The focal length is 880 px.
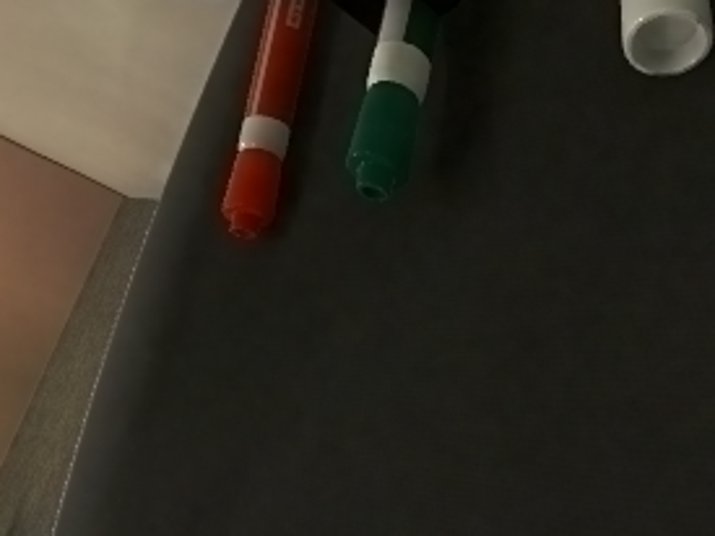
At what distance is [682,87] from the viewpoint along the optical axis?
0.593ft

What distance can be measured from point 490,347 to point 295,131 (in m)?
0.16

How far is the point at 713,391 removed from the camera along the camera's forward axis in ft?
0.47

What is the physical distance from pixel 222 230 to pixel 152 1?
90.3 centimetres

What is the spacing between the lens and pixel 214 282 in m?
0.34

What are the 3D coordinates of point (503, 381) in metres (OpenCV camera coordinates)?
(0.031, 0.024, 0.185)

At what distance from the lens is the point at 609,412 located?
0.16 meters

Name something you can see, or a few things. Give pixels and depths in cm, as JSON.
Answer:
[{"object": "red marker", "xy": [292, 53], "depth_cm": 33.1}]

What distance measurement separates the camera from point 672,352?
6.05 inches

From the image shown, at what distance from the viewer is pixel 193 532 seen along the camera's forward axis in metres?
0.26

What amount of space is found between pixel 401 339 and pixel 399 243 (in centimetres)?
3.2

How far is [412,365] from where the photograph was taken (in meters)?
0.21

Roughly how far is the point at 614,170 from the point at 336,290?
3.85 inches

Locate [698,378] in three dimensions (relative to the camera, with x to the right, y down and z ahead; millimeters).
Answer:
(59, 19, 147)

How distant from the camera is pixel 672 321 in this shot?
157 millimetres
